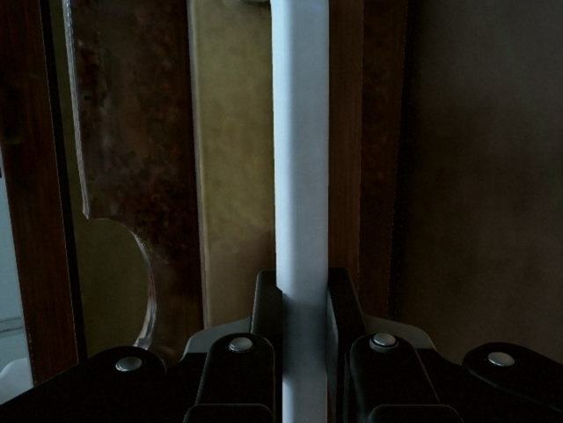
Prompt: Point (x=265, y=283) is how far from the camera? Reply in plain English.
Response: Looking through the camera, point (x=265, y=283) is about 12.6 cm away.

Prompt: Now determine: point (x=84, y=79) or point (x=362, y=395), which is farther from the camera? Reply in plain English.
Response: Depth comparison of point (x=84, y=79) and point (x=362, y=395): the farther is point (x=84, y=79).

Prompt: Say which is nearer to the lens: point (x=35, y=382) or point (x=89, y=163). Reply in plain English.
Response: Of point (x=35, y=382) and point (x=89, y=163), the shallower in depth is point (x=89, y=163).

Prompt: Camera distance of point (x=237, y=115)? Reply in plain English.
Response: The range from the camera to point (x=237, y=115) is 13.6 cm.

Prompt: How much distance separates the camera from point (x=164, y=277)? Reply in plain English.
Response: The depth of point (x=164, y=277) is 14.1 cm.

